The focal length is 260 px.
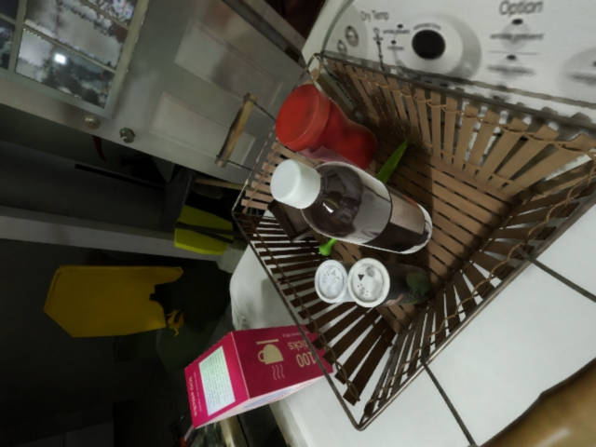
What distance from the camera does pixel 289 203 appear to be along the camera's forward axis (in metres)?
0.178

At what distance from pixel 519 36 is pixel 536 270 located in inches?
7.07

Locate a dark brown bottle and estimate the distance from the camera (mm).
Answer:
(373,204), 193 mm

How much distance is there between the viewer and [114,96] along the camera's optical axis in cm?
119.6

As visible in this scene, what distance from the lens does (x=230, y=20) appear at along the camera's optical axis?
125.6cm

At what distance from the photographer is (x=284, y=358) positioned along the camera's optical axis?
31.3 centimetres

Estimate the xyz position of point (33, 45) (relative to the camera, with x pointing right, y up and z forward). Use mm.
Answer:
(-1009, 681, 1009)

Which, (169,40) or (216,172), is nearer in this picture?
(169,40)

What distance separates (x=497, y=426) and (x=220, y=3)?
5.308ft

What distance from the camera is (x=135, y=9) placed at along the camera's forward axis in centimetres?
108.1

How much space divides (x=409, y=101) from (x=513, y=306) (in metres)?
0.211

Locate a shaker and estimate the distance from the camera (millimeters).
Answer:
(370, 278), 226 millimeters

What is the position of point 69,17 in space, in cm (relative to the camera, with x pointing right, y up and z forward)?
(-87.7, 79.1, 101.3)

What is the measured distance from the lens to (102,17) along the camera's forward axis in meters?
1.055

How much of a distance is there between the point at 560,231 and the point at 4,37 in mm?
1620

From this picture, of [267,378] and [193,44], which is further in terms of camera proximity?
[193,44]

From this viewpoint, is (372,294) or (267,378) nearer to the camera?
(372,294)

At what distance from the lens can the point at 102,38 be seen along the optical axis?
42.85 inches

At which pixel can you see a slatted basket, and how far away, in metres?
(573, 399), 0.103 metres

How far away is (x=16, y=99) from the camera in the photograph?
106.3cm
